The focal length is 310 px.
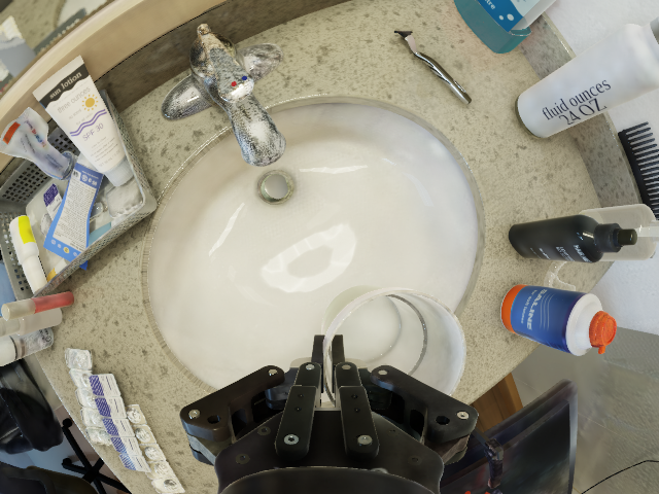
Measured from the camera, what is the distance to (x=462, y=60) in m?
0.348

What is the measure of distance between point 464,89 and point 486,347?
33.7 centimetres

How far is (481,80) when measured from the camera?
35.0 cm

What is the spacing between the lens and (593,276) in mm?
368

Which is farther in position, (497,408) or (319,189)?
(497,408)

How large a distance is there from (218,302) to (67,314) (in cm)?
22.2

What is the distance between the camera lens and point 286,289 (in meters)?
0.455

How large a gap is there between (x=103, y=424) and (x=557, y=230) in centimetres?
58.3

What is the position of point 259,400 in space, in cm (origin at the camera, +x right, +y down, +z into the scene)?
(-3.6, 7.9, 14.3)

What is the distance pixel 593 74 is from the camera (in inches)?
8.03

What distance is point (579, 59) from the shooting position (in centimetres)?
21.9

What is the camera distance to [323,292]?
0.457 meters

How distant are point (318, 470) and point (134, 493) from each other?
0.488 meters

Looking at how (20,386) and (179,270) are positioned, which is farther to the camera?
(20,386)

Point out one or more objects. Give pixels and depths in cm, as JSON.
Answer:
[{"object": "bottle", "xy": [546, 318], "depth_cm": 26.0}, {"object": "white squeeze tube", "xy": [68, 89], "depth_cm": 19.3}]

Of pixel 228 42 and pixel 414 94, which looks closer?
pixel 228 42

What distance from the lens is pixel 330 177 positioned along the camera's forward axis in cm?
47.2

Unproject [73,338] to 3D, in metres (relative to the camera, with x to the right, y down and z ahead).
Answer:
(-0.331, 0.118, 0.293)
